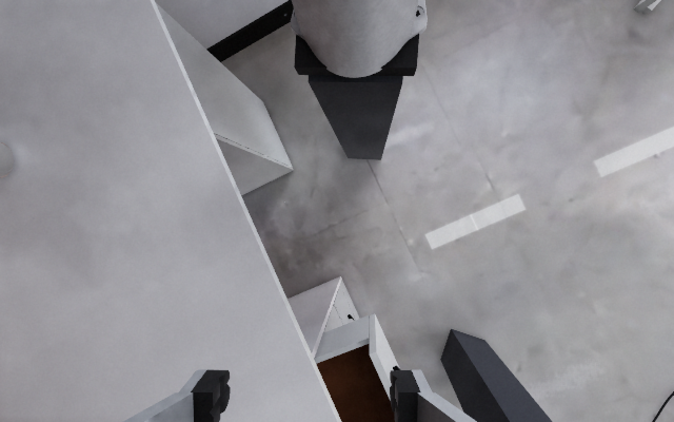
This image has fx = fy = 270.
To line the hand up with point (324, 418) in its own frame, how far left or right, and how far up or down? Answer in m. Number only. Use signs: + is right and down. -0.006, 0.258
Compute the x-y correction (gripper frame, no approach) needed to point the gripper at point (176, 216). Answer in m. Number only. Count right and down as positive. -0.250, -0.056
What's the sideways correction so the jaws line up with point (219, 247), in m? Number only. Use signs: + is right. -0.176
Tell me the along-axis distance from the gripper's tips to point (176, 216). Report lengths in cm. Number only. 30.8
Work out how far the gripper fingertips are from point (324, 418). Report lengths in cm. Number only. 37.4
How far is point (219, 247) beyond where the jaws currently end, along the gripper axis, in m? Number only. 0.298
